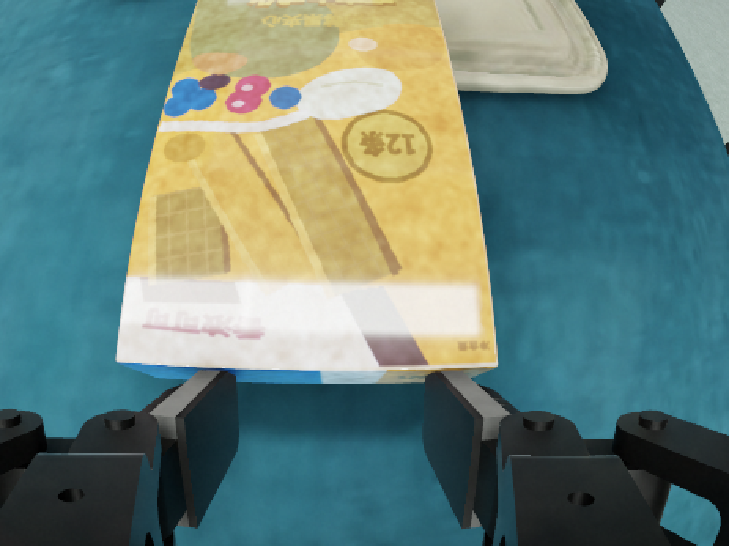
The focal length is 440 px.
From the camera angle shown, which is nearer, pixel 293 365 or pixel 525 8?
pixel 293 365

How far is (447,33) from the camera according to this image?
0.184 meters

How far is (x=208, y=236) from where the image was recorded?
10.1 cm

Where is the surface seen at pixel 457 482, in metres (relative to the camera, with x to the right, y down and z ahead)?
(0.018, 0.038, 0.074)

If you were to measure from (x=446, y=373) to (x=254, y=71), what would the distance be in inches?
3.95

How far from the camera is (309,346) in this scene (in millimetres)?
94

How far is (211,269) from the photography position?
0.098 meters

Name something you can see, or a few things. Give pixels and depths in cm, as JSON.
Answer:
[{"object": "yellow snack box", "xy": [287, 117], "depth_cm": 11.5}]

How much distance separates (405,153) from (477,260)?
0.034m

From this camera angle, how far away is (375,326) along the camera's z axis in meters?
0.097

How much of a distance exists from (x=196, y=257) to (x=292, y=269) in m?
0.023

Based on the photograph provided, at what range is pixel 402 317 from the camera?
3.85 inches

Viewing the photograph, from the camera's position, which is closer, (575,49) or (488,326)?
(488,326)

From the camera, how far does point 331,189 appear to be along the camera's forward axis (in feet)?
0.354

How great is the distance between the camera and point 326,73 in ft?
0.400

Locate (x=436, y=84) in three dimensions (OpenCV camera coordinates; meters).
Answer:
(0.022, -0.056, 0.123)

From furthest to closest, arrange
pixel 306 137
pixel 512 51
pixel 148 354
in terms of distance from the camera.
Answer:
pixel 512 51, pixel 306 137, pixel 148 354

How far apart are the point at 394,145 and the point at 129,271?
7.5 centimetres
